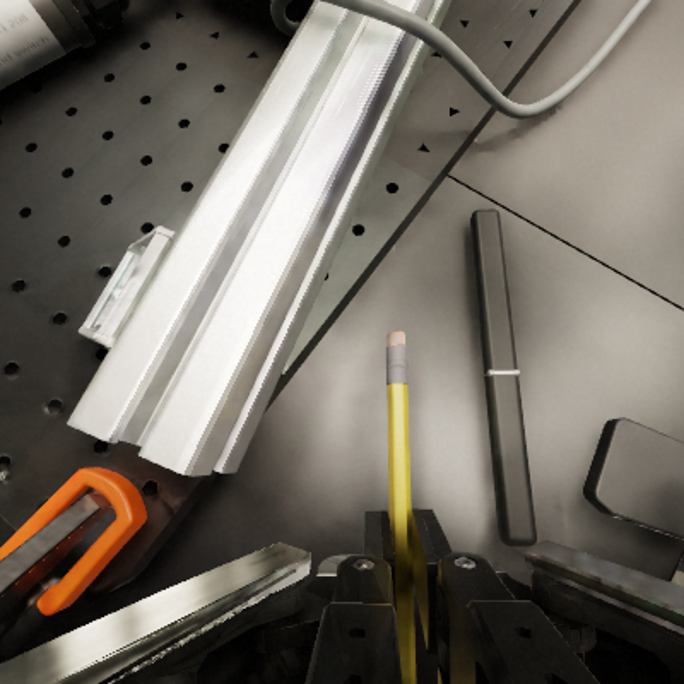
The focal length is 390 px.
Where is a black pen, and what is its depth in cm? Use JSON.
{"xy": [522, 515], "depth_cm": 13.8}
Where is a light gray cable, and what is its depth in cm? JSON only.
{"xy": [356, 5], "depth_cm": 13.7}
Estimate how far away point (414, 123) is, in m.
0.184
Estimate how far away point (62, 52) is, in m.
0.190
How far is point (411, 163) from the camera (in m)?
0.177
